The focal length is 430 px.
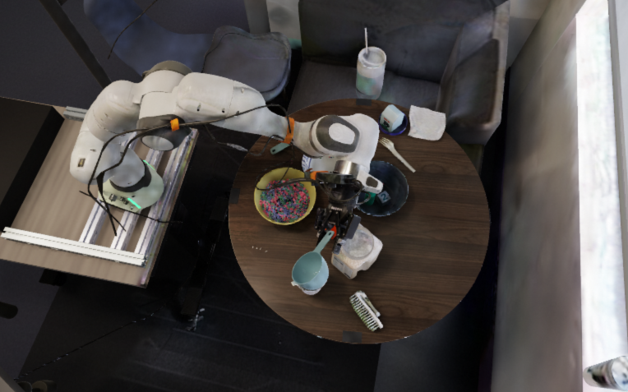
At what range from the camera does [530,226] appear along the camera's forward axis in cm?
184.7

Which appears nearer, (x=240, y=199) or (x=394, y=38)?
(x=240, y=199)

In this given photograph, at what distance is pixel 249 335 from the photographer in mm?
2160

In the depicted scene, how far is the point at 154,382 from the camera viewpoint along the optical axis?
2080mm

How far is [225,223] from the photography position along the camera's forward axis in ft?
7.871

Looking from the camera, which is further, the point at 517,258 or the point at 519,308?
the point at 517,258

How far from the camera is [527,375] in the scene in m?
1.602

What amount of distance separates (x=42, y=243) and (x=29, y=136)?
40.6cm

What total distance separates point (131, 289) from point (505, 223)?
195.7 centimetres

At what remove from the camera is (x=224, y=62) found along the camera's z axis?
2230 millimetres

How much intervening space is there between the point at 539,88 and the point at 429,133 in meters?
1.058

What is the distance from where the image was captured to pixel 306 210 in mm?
1235

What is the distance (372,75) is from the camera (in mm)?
2086

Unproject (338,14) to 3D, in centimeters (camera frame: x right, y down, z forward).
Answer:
(11.8, -88.2, 208.7)

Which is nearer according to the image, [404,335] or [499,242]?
[404,335]

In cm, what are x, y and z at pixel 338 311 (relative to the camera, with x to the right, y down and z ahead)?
(6.5, 30.8, 115.0)

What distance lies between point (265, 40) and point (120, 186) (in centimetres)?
127.8
